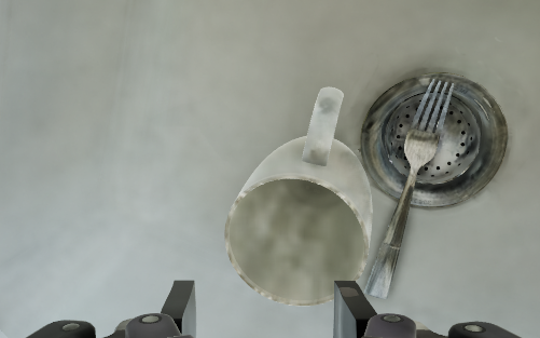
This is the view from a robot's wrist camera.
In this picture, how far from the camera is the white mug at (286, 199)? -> 19.7 inches
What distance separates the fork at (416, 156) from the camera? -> 19.6 inches
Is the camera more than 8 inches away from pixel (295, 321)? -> Yes
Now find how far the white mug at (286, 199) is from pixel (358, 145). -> 3.0 inches
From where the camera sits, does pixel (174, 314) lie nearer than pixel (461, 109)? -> Yes
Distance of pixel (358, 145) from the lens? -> 19.8 inches
